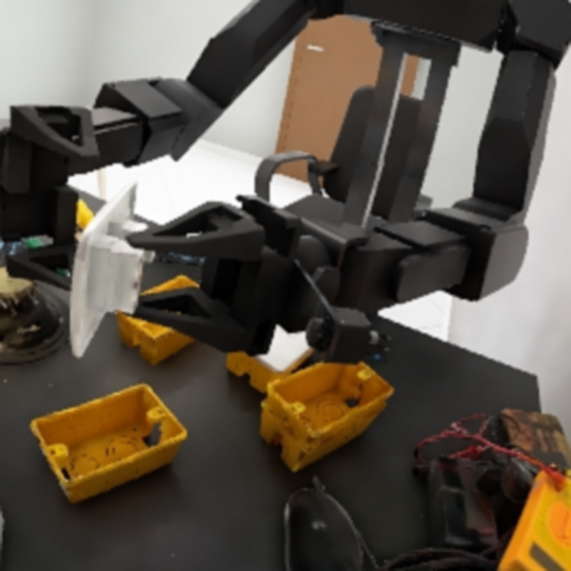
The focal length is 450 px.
line length the yellow box at (98, 434) to the white switch plate at (115, 283): 19.2 cm
camera range to the white switch plate at (115, 283): 24.9 cm
measured depth of the point at (268, 162): 154.1 cm
the point at (359, 236) or the point at (421, 423) in front: The point at (359, 236)
the yellow box at (98, 434) depth: 36.7 cm
distance camera to the point at (175, 408): 42.9 cm
distance from camera to the point at (440, 480): 39.1 cm
the point at (92, 535) vs the point at (455, 54) closest: The point at (92, 535)
